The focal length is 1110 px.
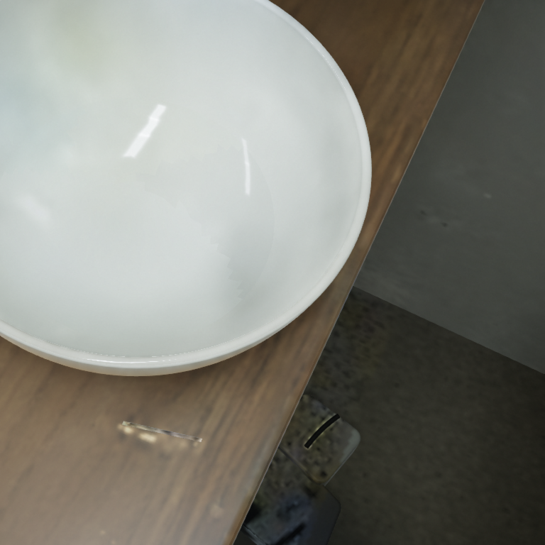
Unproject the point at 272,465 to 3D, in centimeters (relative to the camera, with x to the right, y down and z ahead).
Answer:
(0.0, 21.5, 122.9)

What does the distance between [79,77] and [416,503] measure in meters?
0.966

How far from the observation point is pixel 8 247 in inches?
14.37

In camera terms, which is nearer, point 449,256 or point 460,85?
point 460,85

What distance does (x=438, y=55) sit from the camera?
0.445 meters

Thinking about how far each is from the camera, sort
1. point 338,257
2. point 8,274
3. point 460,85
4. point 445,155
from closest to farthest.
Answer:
point 338,257, point 8,274, point 460,85, point 445,155

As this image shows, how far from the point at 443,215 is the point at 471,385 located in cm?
26.6

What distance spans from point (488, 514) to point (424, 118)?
3.030 feet

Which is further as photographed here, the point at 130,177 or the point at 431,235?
the point at 431,235

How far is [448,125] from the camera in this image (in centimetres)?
104.4

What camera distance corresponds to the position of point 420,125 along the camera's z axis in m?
0.429

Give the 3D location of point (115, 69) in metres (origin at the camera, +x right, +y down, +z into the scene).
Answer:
(-0.055, -0.071, 0.389)

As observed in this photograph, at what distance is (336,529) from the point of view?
4.064 feet

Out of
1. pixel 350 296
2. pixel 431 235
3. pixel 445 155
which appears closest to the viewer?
pixel 445 155

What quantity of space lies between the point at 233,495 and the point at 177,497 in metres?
0.018

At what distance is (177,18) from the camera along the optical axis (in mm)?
380

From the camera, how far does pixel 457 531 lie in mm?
1255

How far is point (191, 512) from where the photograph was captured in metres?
0.351

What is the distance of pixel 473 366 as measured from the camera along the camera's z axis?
4.424 feet

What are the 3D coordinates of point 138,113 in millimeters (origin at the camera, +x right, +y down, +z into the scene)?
(-48, -57, 395)

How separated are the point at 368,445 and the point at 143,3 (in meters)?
0.969

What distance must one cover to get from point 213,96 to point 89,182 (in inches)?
2.09

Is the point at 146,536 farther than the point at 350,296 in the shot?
No
